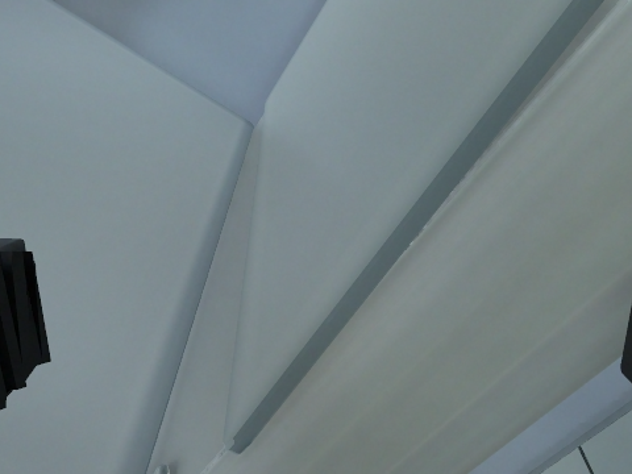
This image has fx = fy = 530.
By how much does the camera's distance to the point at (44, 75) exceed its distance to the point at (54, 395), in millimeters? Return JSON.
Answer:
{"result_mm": 160}
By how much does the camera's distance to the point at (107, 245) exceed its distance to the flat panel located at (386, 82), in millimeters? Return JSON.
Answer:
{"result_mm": 108}
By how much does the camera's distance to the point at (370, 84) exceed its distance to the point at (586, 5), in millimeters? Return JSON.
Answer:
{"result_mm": 90}
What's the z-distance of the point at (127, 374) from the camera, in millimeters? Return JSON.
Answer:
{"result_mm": 220}
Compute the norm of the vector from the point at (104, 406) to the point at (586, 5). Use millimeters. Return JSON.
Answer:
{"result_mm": 199}
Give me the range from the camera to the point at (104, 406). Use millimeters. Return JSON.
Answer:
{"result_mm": 204}
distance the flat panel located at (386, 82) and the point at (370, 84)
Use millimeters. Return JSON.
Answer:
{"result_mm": 16}
